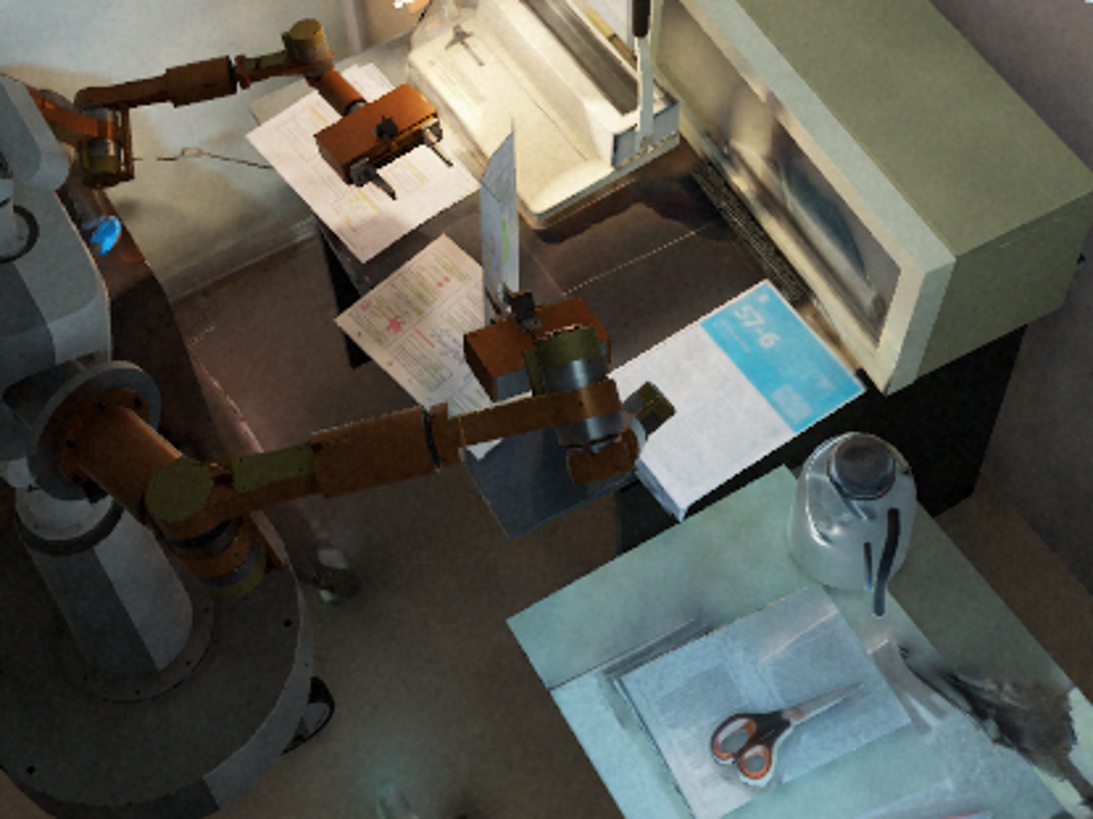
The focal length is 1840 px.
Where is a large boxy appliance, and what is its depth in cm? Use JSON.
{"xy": [773, 61], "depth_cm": 241.6}
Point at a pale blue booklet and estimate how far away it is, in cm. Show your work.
Location: (754, 675)
Edges: (656, 756), (860, 642)
Size in the image = √((860 - 656)² + (756 - 642)²) = 234 px
Actual size ≈ 30.3 cm
Depth = focal length · actual size / size in the image = 1840 · 30.3 / 234 = 238.3 cm
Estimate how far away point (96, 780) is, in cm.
270.3
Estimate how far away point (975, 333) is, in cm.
239.1
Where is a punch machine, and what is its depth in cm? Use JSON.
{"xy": [512, 53], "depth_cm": 278.6}
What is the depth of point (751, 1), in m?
2.483
